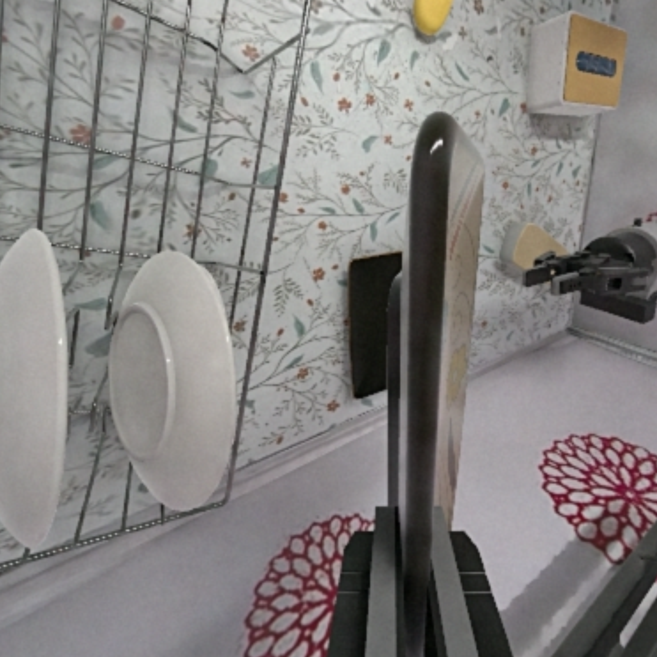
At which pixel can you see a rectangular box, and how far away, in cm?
[549,71], 38.2 cm

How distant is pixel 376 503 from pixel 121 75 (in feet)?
1.714

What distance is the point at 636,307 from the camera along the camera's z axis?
1.196ft

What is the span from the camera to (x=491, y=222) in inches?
19.33

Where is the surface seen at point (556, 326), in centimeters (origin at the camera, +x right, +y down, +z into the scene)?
(54.3, -1.9, 67.5)

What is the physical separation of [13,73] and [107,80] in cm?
5.5

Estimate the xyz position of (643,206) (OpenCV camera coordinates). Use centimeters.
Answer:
(66.4, -26.3, 53.3)

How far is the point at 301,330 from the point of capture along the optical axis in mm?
433

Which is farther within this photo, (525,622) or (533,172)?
(533,172)

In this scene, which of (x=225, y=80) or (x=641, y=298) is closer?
(x=225, y=80)

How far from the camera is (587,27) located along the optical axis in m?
0.350

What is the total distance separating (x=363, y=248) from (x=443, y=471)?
0.294 m

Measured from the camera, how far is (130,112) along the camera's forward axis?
0.964 ft

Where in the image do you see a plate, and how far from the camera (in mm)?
(0, 434), 213 mm

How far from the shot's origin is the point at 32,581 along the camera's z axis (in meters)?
0.440

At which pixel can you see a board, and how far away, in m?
[431,399], 0.052 m

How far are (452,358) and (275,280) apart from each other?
238 mm

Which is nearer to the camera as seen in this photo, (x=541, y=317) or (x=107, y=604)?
(x=107, y=604)

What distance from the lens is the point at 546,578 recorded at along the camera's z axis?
344mm

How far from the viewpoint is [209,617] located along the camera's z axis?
0.391 meters
